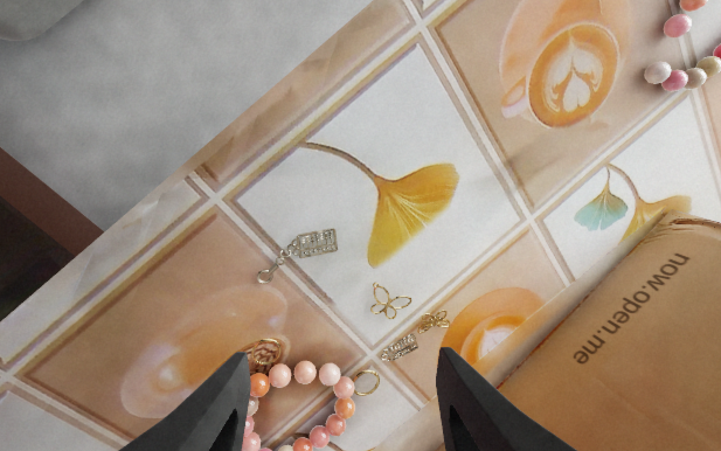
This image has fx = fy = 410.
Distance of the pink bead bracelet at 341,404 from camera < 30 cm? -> Yes
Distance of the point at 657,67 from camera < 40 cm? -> Yes
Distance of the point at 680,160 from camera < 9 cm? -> No
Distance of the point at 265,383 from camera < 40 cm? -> Yes
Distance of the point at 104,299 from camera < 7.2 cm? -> No
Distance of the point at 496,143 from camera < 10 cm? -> No
